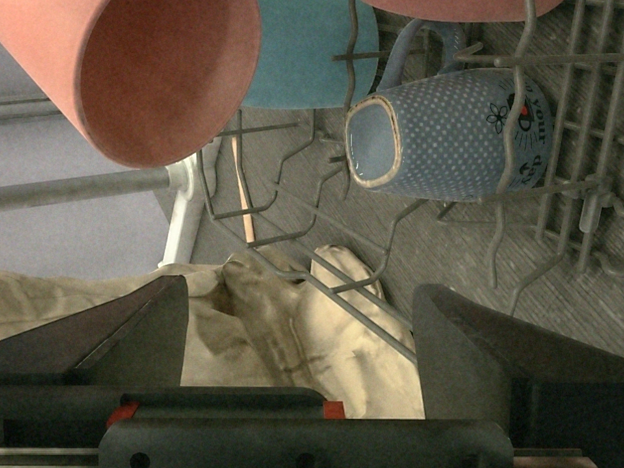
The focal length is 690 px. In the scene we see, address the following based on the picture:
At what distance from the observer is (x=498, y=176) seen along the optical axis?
33.9 centimetres

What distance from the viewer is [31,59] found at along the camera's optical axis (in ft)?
0.843

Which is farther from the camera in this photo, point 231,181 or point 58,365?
point 231,181

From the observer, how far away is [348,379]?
489 millimetres

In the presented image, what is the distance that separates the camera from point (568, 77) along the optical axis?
0.333 meters

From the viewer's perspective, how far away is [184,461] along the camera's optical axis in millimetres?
83

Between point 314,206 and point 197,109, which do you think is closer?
point 197,109

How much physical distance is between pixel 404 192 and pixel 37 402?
264mm

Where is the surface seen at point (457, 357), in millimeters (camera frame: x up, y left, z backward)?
(-24, -28, -134)

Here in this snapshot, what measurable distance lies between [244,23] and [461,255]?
0.715ft

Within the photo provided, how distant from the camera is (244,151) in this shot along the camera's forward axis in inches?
26.39

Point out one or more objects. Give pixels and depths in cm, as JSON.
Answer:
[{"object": "white bar", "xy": [189, 181], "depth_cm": 73.0}, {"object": "grey wire dish rack", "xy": [593, 194], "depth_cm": 32.7}]

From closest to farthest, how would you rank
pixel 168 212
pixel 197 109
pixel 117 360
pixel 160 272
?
pixel 117 360, pixel 197 109, pixel 160 272, pixel 168 212

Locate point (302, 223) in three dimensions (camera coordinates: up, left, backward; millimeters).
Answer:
(9, 8, -599)

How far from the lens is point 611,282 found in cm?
34.6

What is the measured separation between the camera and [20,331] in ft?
1.273

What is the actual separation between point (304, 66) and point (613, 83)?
0.592 ft

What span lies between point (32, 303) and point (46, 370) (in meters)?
0.342
